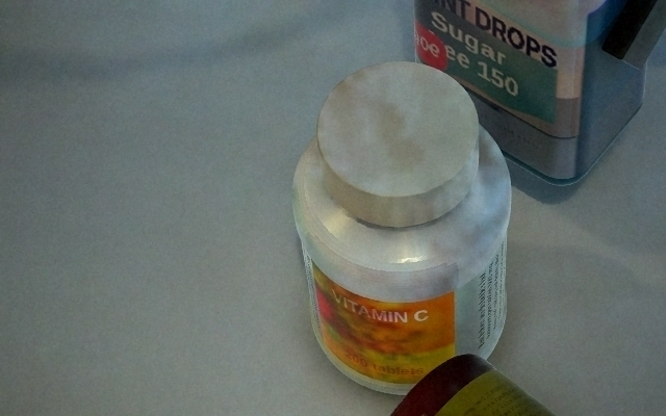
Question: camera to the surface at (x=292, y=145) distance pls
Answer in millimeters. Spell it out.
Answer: Five hundred forty millimetres.

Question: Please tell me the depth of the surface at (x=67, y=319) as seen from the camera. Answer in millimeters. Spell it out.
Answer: Five hundred fourteen millimetres.

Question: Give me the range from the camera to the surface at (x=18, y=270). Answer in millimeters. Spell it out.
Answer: Five hundred twenty-four millimetres.

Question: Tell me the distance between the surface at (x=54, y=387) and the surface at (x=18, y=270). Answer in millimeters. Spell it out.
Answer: Forty-one millimetres.

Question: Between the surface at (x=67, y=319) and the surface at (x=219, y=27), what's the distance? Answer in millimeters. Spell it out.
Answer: One hundred thirteen millimetres.

